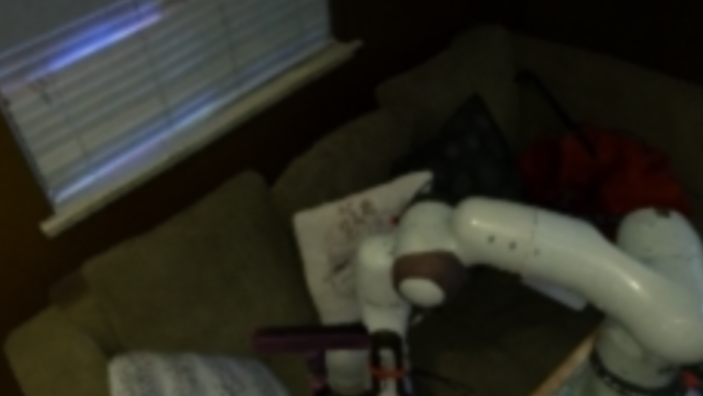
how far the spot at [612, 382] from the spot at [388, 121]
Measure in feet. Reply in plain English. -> My estimate is 3.1ft.
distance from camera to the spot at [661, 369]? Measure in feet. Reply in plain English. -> 3.4ft, roughly.
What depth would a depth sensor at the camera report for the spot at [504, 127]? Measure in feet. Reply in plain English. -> It's 7.2ft away.
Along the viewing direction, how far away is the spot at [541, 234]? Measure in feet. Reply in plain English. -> I'd estimate 3.1ft.
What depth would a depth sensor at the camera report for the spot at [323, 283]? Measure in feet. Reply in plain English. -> I'd estimate 5.4ft.
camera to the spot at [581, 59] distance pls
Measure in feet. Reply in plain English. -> About 6.9ft.
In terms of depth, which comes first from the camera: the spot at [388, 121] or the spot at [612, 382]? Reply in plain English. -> The spot at [612, 382] is nearer the lens.
